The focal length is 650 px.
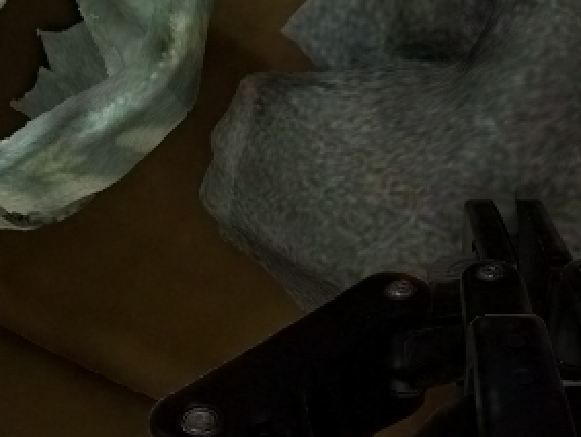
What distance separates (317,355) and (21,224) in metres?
0.187

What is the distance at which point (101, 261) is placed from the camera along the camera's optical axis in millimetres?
364

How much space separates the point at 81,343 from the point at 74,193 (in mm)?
203

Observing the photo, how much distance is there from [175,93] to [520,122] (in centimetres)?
12.0

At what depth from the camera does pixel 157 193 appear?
0.336m

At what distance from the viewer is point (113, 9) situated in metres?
0.291

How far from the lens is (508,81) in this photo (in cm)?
17.3

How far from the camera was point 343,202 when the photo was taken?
8.02 inches

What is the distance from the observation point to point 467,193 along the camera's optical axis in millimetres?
171

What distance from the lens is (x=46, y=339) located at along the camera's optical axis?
42.2 centimetres

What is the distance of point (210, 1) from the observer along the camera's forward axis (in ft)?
0.745

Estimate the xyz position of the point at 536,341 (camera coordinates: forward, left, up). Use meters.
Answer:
(0.091, -0.036, -0.019)

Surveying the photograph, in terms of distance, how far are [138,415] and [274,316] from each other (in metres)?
0.144

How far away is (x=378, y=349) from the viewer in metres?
0.121

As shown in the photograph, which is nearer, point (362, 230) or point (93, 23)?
point (362, 230)

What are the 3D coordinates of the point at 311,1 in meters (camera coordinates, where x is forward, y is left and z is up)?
(0.227, -0.007, 0.079)

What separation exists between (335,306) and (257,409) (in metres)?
0.029

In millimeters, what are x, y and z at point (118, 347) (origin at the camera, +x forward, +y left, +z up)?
(405, 111, -84)

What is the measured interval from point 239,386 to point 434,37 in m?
0.161
